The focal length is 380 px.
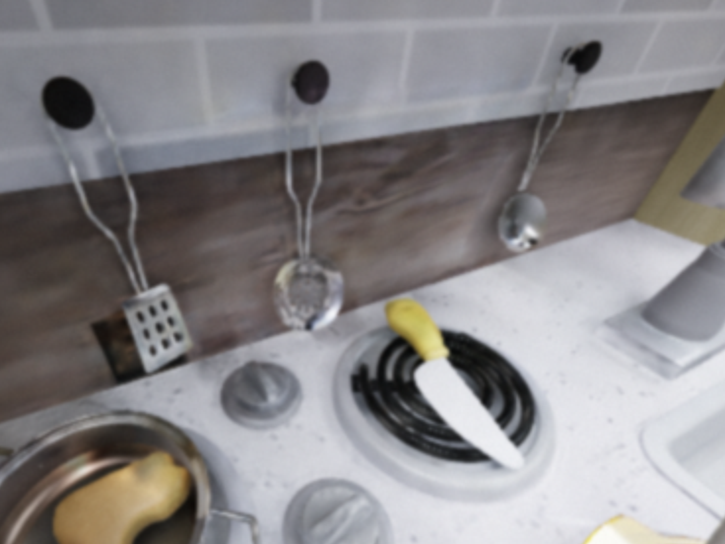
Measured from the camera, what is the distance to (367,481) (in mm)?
191

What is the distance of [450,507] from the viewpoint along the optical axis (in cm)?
19.0

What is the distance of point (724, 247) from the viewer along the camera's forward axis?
30.7cm

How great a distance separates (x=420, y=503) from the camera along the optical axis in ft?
0.617

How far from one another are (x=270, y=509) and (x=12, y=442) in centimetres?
15.9

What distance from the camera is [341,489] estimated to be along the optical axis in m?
0.173

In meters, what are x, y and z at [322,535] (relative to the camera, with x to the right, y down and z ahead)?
(-0.021, 0.117, 0.146)

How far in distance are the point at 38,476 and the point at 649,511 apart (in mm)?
301

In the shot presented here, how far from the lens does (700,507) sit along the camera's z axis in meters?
0.221

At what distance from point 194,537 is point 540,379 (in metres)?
0.245

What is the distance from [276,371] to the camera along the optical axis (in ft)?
0.759

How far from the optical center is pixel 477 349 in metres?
0.276

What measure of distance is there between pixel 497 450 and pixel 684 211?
0.423 meters

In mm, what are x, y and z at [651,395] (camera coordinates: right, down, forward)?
(176, 90, 288)

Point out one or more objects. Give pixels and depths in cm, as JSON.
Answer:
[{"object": "white utensil", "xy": [448, 405], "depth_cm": 22.1}, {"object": "tap spout", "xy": [720, 180], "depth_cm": 23.5}, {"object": "toy food", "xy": [131, 501], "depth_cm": 12.2}, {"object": "silver slotted spatula", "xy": [132, 306], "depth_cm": 18.0}, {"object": "stove knob", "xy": [333, 539], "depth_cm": 15.0}, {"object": "silver round skimmer", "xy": [314, 322], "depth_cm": 25.8}]
